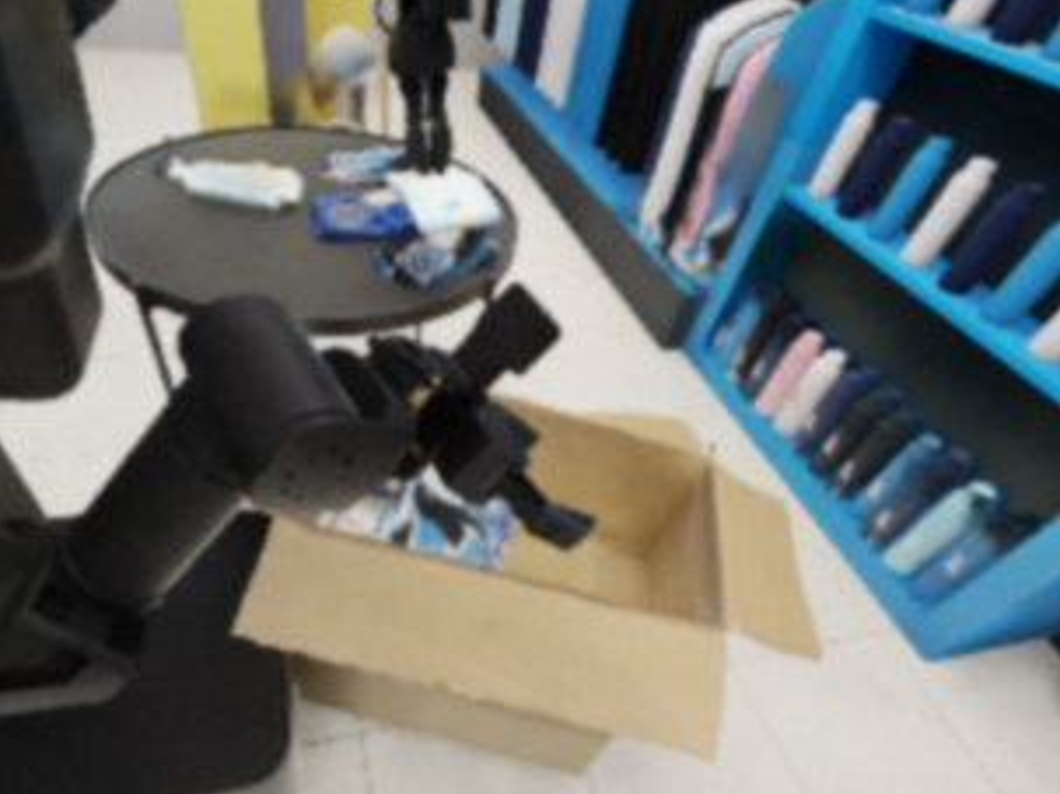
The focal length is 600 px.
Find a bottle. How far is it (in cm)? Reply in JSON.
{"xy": [858, 459], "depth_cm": 166.5}
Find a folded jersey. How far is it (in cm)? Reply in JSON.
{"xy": [432, 250], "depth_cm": 104.8}
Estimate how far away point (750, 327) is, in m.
2.022
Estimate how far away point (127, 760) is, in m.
0.894
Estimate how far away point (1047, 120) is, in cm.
132.2
